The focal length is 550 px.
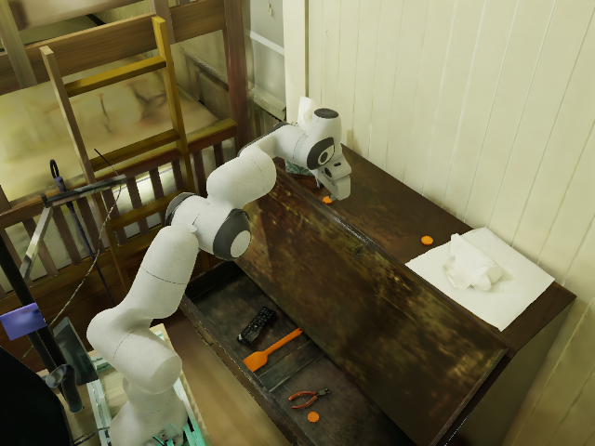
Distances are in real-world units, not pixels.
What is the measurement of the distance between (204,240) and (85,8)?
40.81 inches

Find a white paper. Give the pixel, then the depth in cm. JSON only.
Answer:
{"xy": [489, 304], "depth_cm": 141.8}

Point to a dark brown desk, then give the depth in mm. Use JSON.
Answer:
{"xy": [422, 374], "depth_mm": 1423}

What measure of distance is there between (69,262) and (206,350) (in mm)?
749

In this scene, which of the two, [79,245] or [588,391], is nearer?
[588,391]

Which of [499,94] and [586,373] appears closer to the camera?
[499,94]

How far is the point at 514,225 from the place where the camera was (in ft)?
5.022

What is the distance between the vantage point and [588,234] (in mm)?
1359

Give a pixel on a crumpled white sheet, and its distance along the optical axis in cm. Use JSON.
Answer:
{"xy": [459, 270], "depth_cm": 149.6}

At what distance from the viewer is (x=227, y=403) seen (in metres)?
2.378

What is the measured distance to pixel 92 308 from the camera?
7.988 ft

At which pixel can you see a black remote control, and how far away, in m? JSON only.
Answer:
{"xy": [257, 331], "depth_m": 1.789}

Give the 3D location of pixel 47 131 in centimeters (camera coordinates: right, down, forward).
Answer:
(-113.5, -41.6, 248.3)

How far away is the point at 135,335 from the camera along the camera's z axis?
47.27 inches

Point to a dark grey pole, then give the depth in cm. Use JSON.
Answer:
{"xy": [85, 241], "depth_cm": 214.3}

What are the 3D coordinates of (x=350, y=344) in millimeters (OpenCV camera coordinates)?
(153, 346, 1558)

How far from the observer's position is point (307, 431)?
5.135ft

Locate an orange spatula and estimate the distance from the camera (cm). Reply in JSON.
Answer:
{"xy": [255, 360], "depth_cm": 172.7}

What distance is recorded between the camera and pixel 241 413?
2342 mm

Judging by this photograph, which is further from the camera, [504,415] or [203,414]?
[203,414]

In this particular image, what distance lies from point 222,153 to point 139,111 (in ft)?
1.741

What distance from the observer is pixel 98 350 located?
122.5cm

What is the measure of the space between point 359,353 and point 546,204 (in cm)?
63.9
